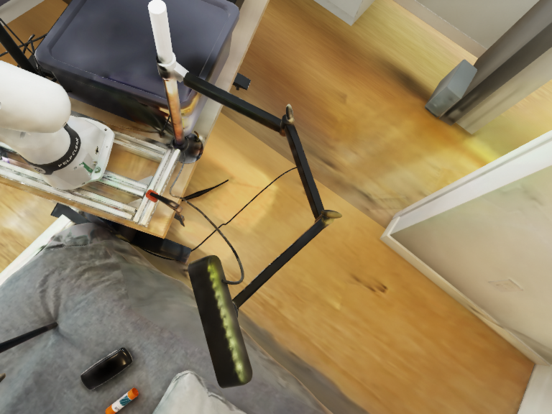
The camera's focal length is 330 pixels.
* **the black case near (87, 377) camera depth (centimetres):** 102
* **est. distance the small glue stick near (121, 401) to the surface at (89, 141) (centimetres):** 77
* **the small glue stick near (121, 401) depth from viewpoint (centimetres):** 101
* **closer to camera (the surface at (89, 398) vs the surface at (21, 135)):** surface at (21, 135)
